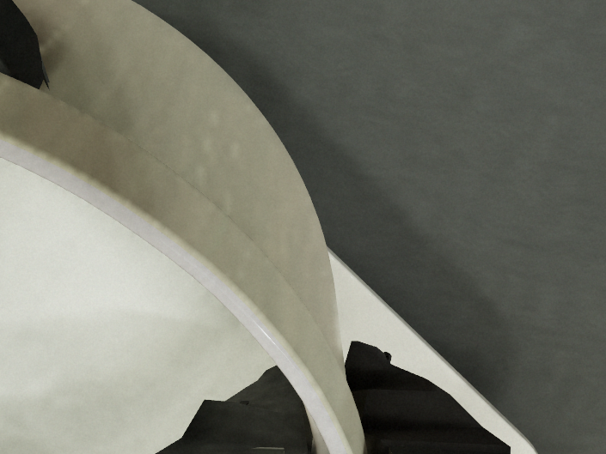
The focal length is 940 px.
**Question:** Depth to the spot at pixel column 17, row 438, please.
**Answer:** 16.4 centimeters, roughly.

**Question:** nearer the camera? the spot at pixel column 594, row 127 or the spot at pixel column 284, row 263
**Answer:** The spot at pixel column 284, row 263, by the look of it.

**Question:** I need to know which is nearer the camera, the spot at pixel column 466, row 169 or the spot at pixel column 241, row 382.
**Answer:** It's the spot at pixel column 241, row 382.

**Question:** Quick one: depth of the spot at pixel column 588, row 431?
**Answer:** It's roughly 26.3 centimeters from the lens.

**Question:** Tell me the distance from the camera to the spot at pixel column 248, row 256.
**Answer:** Approximately 8.3 centimeters.

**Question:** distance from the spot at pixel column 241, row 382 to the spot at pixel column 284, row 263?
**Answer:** Roughly 6.4 centimeters in a straight line.

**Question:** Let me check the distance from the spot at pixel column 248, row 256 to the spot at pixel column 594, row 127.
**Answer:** My estimate is 15.2 centimeters.

